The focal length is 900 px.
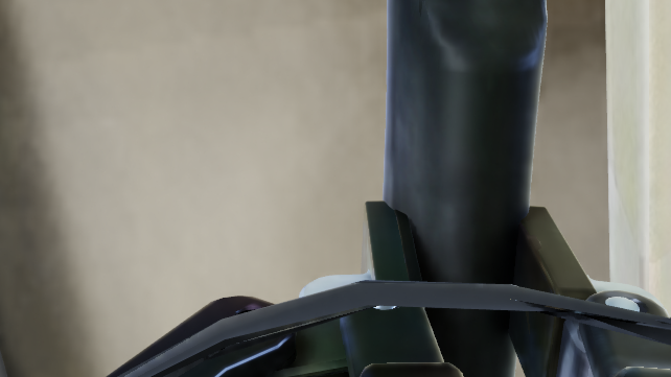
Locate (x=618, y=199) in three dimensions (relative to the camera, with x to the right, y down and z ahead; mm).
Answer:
(83, 3, 266)

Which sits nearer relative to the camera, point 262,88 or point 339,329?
point 339,329

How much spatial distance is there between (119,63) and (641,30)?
9.43 inches

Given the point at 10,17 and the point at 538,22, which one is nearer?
the point at 538,22

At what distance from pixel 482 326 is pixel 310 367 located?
5.2 cm

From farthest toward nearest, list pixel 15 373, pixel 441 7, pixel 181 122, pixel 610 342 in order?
pixel 15 373
pixel 181 122
pixel 441 7
pixel 610 342

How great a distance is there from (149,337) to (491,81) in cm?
32.8

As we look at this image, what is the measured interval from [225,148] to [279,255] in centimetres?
6.0

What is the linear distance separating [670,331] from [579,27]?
36.2 cm

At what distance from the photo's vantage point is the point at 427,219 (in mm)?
158

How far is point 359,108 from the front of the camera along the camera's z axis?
1.380 feet

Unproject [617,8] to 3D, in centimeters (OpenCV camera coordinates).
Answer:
(7.7, -4.9, 24.7)

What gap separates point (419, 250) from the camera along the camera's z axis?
0.525 ft

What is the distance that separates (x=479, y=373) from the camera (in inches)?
6.50

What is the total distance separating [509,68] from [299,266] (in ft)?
0.986

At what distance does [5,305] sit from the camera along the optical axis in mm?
426

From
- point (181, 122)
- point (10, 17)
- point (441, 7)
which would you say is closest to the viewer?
point (441, 7)

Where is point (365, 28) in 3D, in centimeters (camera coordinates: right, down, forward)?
(1.3, -7.3, 40.9)

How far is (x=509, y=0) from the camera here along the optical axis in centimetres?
15.7

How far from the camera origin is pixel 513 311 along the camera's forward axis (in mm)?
163

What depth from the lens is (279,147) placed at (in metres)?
0.421

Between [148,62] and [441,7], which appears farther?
[148,62]

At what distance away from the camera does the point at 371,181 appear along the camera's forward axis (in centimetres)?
43.3
